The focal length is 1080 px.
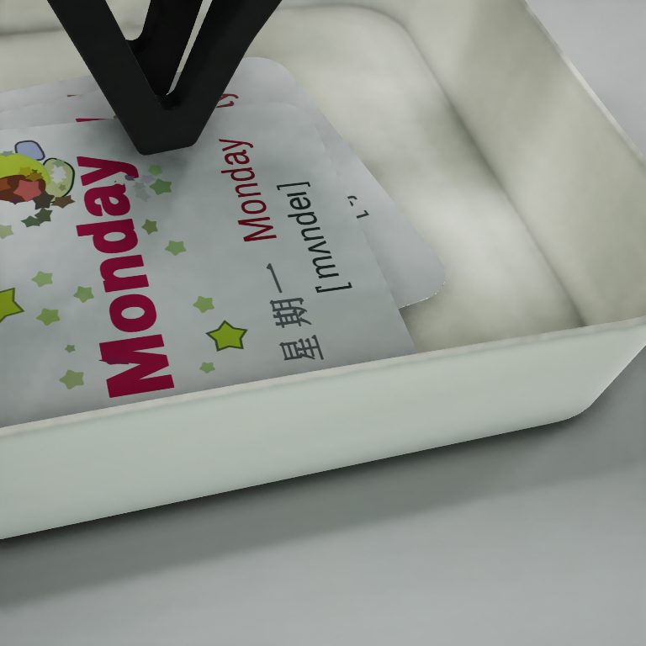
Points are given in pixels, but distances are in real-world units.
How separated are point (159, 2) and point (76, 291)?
0.077 m

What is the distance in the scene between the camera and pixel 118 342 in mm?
226

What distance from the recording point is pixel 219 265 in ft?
0.800

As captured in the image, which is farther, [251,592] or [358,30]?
[358,30]

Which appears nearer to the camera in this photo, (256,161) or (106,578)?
(106,578)

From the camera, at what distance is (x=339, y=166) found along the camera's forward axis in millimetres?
274

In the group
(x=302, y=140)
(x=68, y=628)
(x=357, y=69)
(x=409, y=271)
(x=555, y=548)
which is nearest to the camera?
(x=68, y=628)

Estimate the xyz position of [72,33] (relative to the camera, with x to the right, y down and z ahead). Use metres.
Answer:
(-0.051, -0.058, 0.218)

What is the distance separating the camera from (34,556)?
214 millimetres

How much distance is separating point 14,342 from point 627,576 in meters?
0.136

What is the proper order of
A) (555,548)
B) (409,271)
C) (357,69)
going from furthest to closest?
(357,69) > (409,271) > (555,548)

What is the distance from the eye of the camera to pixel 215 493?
0.734 ft

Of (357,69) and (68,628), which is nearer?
(68,628)

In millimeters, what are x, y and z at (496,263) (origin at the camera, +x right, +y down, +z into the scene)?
(44, -15, 275)

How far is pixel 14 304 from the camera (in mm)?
230

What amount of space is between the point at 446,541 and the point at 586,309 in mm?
74

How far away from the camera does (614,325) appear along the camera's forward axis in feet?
0.687

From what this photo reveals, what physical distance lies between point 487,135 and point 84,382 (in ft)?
0.462

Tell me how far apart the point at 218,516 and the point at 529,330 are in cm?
8.9

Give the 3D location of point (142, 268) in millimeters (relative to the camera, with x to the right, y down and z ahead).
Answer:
(-40, -12, 241)

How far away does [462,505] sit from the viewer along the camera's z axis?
9.08 inches

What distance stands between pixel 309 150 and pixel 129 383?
0.086 meters

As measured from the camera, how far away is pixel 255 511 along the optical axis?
225mm
